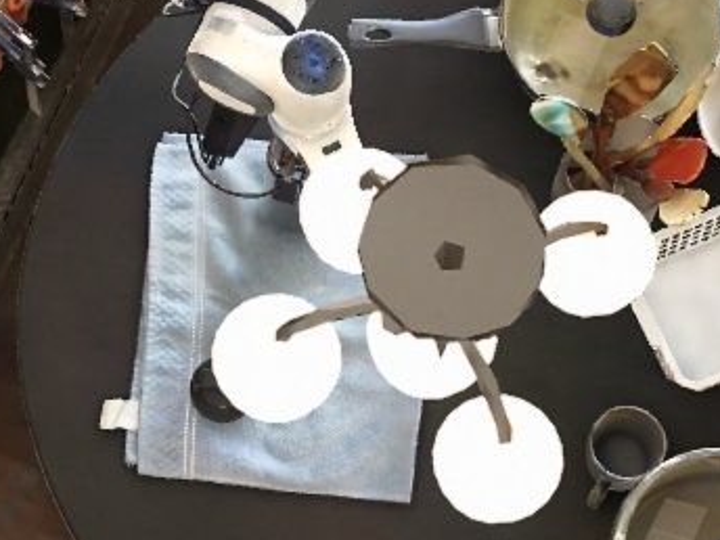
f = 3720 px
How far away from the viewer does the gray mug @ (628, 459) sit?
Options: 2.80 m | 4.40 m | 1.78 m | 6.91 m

4.40 m

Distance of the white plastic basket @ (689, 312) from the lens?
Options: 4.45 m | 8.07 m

4.45 m

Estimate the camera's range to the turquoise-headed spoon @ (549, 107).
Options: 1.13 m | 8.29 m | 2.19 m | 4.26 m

4.26 m

